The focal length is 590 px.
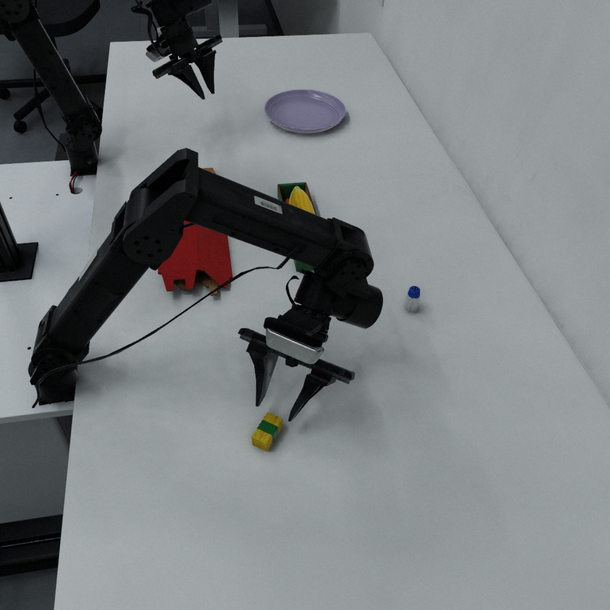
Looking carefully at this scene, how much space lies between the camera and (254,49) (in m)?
1.730

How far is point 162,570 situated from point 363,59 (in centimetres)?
147.3

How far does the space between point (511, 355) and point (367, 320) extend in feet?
0.929

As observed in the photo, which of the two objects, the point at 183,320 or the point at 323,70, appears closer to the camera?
the point at 183,320

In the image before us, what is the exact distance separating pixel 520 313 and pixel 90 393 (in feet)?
2.334

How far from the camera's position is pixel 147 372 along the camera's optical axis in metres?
0.905

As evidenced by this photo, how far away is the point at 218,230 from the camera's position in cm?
68.8

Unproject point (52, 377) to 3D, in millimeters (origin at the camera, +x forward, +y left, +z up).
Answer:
(826, 352, -101)

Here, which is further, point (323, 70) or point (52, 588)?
point (323, 70)

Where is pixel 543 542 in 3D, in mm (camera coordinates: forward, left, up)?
(744, -299, -297)

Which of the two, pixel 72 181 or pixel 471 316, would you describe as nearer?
pixel 471 316

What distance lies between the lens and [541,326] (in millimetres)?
1001

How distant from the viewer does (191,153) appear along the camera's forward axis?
0.679 m

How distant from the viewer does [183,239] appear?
1076 millimetres

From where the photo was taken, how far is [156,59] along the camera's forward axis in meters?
1.236

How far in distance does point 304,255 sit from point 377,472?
0.311m

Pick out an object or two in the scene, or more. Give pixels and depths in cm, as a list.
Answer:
- purple plate (288, 112): 147.0 cm
- small yellow block (261, 441): 80.4 cm

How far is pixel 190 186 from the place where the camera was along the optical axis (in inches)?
25.01
